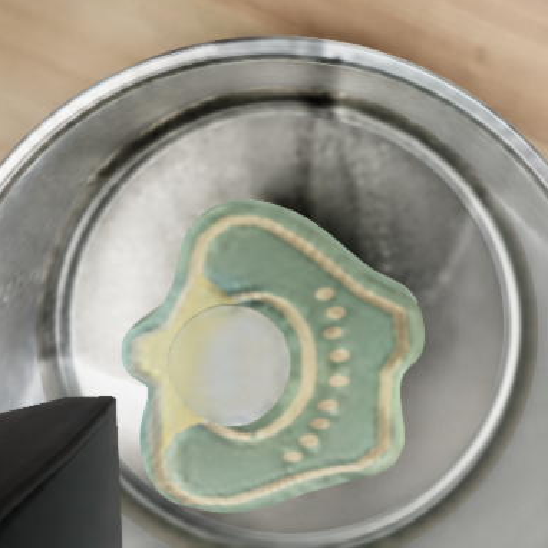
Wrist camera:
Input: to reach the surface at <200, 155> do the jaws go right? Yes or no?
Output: no
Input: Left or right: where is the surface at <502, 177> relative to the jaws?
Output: right
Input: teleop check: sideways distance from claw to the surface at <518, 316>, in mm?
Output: right: 31
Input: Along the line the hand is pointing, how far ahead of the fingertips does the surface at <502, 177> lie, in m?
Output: 0.027
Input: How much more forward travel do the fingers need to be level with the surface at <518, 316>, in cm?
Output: 4.3
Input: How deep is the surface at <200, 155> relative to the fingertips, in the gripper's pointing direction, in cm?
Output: 4.1
